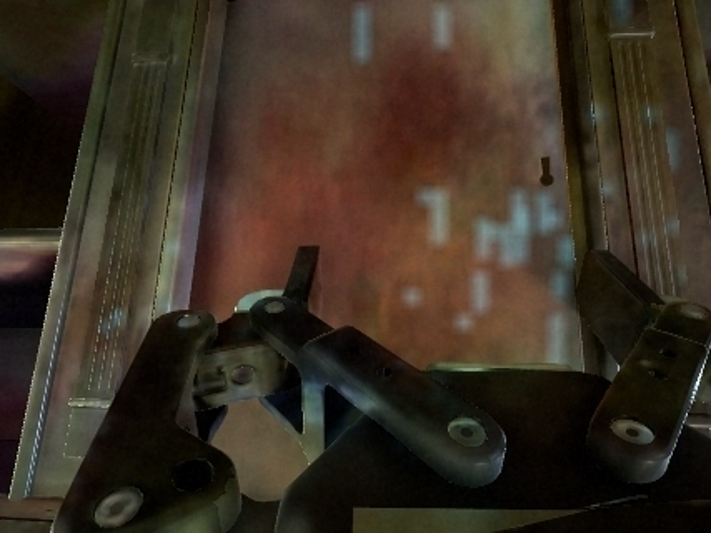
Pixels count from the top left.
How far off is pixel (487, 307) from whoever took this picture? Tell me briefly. 168 mm.
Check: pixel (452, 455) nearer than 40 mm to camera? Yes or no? No.
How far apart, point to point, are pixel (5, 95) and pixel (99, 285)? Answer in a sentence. It's about 201 mm.
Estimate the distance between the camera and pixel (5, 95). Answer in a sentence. Its depth is about 311 mm.
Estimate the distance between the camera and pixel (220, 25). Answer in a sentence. I'd estimate 230 mm.
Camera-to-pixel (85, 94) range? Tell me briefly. 324 mm or so.
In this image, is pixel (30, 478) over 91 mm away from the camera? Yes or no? Yes.
